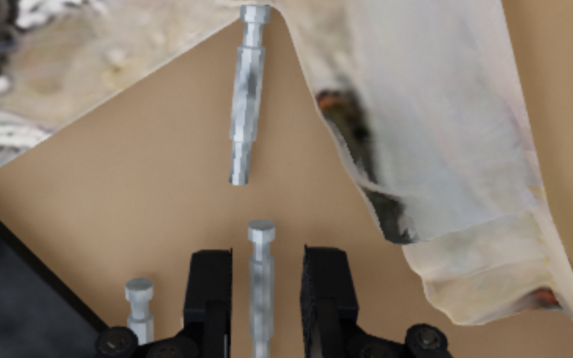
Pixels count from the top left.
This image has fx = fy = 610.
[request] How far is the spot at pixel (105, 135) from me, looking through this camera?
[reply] Roughly 13.2cm
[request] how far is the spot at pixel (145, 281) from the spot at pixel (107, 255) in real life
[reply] Roughly 1.1cm
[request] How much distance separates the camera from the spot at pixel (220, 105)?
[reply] Roughly 13.2cm
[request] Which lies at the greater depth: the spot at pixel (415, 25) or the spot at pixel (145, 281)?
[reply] The spot at pixel (145, 281)
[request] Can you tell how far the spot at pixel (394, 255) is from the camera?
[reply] Roughly 14.6cm
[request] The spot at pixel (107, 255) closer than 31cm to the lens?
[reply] Yep
